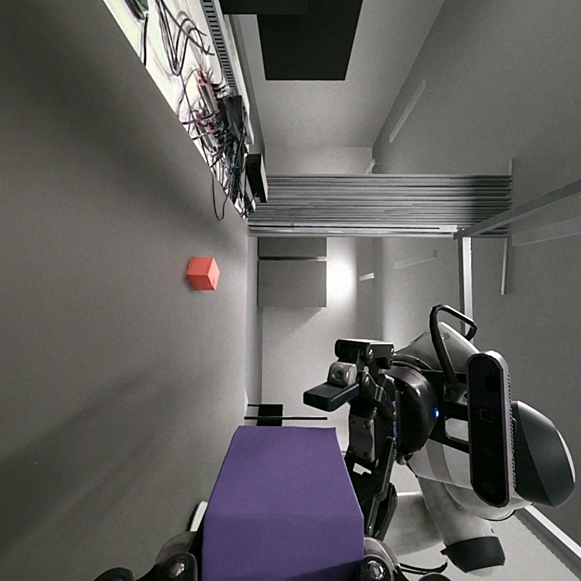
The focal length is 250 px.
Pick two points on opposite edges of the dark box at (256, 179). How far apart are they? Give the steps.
Physical size ~ 25.2 cm
Edge pixels: (252, 153), (260, 202)
Size in pixels = sqrt((260 - 252)**2 + (202 - 153)**2) = 50 px
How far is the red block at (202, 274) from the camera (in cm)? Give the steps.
Physical size ~ 8.5 cm
Edge pixels: (202, 290), (203, 257)
Size in pixels = sqrt((203 - 202)**2 + (290 - 257)**2) = 33 px
Distance from the camera = focal length * physical size / size in pixels = 250 * 8.5 / 33 = 64.4 cm
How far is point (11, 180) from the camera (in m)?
0.229
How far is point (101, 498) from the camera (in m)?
0.339
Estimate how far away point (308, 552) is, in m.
0.088
